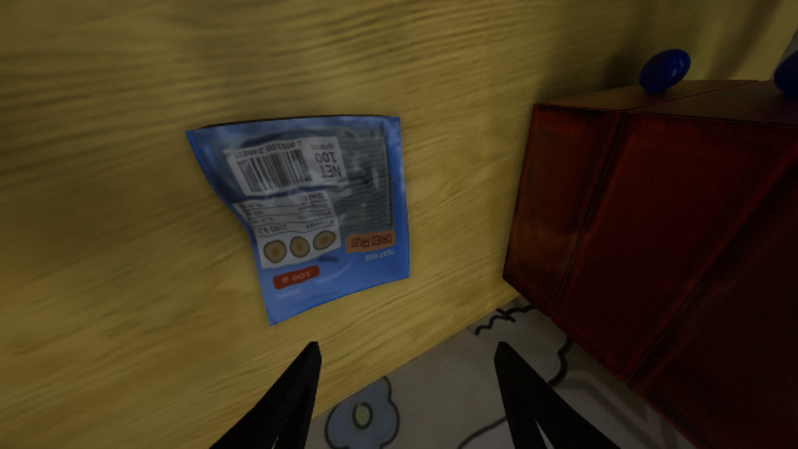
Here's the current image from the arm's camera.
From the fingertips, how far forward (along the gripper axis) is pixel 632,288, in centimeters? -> 6.9
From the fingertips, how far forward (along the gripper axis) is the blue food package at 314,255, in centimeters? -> 8.7
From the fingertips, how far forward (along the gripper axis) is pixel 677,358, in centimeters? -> 3.5
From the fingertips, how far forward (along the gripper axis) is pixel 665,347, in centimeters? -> 4.2
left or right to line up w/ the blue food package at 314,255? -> left
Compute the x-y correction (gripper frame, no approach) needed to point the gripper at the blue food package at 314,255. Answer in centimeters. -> left by 7.0, down by 1.1
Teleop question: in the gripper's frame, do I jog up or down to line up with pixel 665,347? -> down
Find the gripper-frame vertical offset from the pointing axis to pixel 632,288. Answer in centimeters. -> down by 3.0
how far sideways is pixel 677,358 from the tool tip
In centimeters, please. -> right by 19.1
